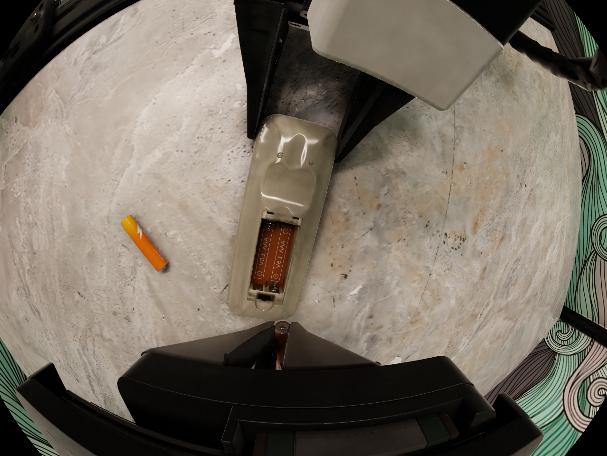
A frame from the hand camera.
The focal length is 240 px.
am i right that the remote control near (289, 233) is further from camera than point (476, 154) no
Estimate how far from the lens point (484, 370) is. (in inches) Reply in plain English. Depth: 10.7 in.
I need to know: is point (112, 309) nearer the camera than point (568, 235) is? yes
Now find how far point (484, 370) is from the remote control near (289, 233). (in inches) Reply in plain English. Best guess: 16.3 in.
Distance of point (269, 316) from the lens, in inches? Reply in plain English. Approximately 5.9 in.
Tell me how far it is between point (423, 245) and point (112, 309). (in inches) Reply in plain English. approx 10.6 in
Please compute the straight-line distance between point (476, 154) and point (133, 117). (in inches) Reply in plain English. ~11.2 in
